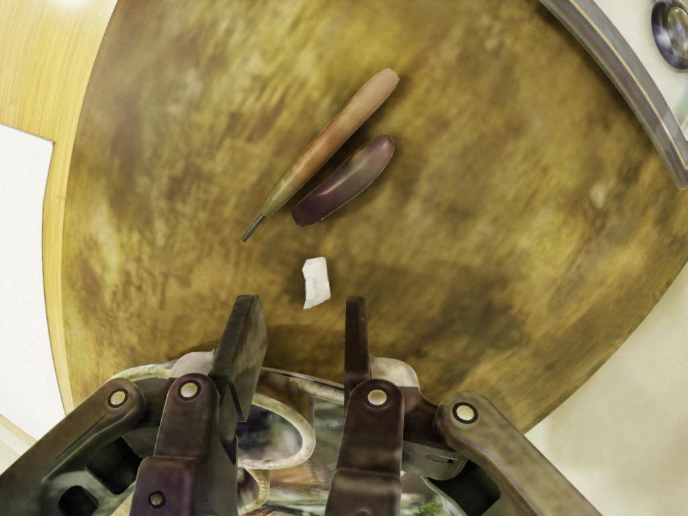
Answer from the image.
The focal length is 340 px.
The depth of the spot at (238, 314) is 0.098 m.
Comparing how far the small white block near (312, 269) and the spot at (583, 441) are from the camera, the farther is the spot at (583, 441).
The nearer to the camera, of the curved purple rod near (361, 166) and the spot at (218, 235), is the curved purple rod near (361, 166).
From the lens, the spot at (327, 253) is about 0.148 m away.
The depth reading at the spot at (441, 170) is 0.130 m.
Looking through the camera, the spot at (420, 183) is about 0.132 m away.
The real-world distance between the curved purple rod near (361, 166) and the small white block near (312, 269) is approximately 0.050 m.
